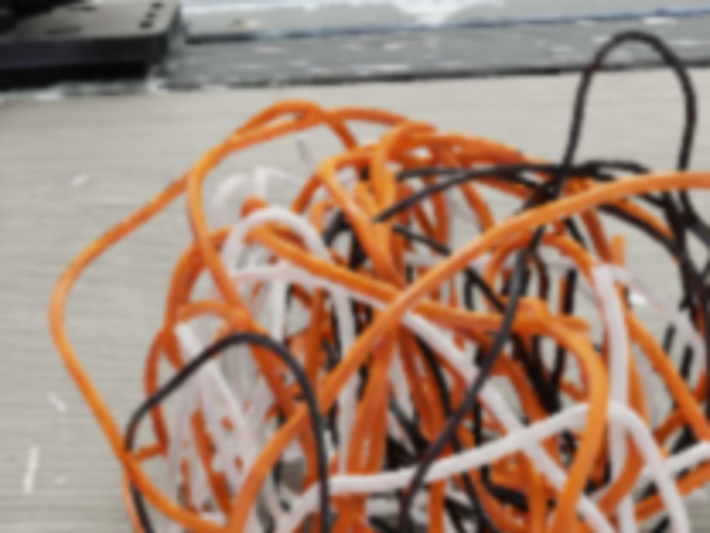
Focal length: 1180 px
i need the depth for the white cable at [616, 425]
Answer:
~17.3 cm.
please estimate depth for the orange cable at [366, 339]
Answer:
~15.5 cm.
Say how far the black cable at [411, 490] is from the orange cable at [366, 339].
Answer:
~2.0 cm.
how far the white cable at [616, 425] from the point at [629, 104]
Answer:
~28.2 cm.
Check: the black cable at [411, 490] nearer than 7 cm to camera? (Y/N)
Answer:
N.
